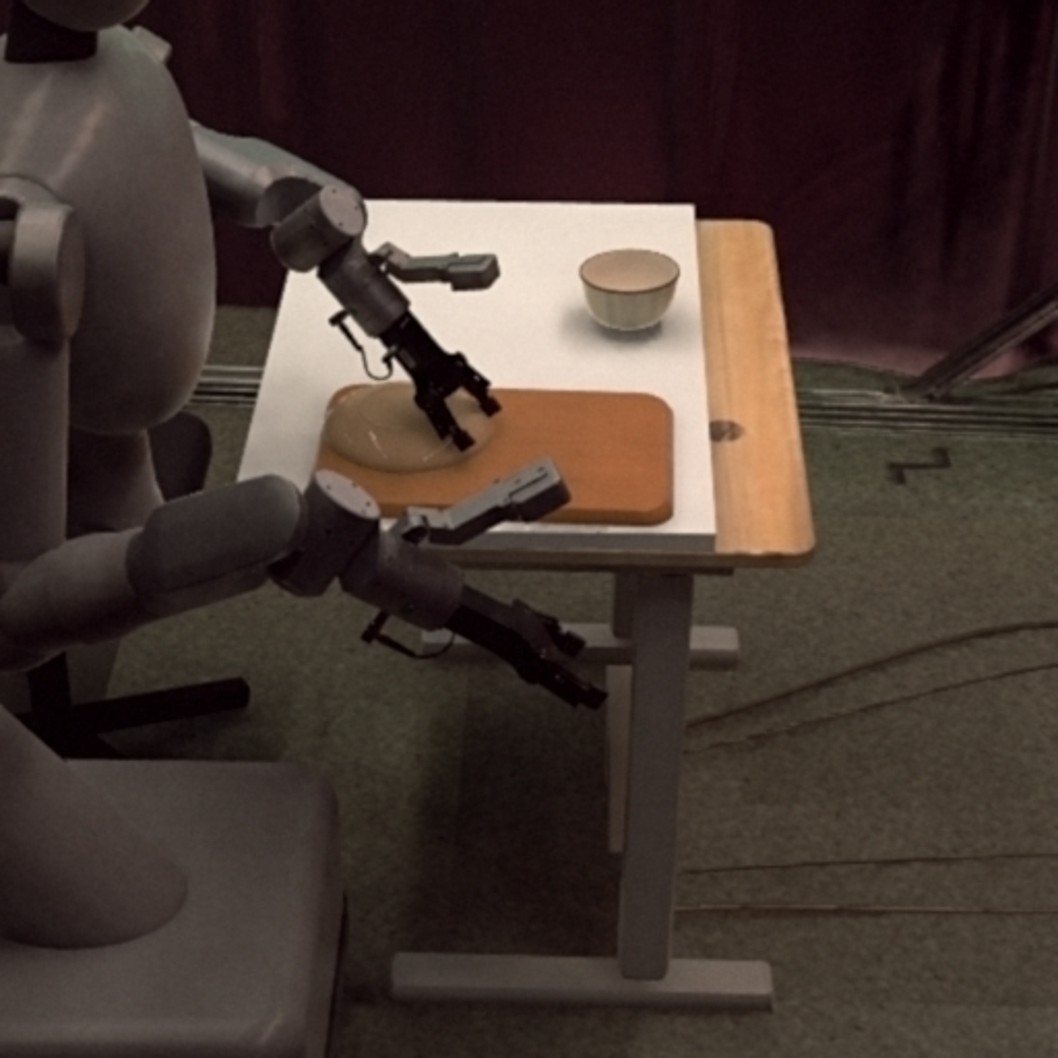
1. I need the width of the bowl.
11 centimeters
2. Depth estimate for the bowl, please.
281 centimeters
